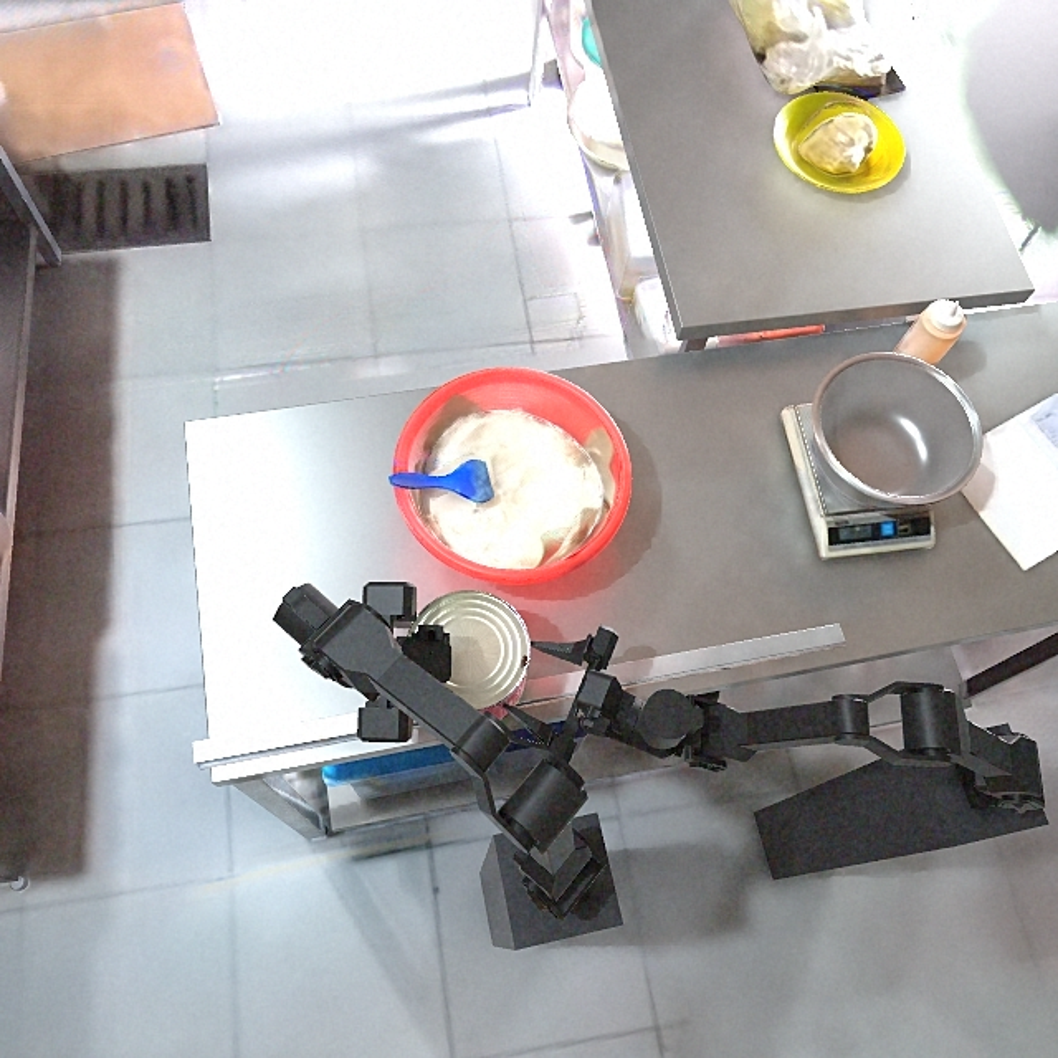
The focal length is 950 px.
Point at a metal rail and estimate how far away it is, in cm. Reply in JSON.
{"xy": [792, 640], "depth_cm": 135.7}
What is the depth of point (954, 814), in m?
1.289
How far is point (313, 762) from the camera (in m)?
1.255
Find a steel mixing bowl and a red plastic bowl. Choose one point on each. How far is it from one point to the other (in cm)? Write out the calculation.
Steel mixing bowl: at (911, 424), depth: about 143.7 cm
Red plastic bowl: at (561, 400), depth: about 137.4 cm
Difference across the image: about 53.0 cm
Depth difference = 143.7 - 137.4 = 6.3 cm
Straight-line distance = sqrt(difference across the image^2 + depth difference^2) = sqrt(53.0^2 + 6.3^2) = 53.4 cm
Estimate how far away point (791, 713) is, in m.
1.069
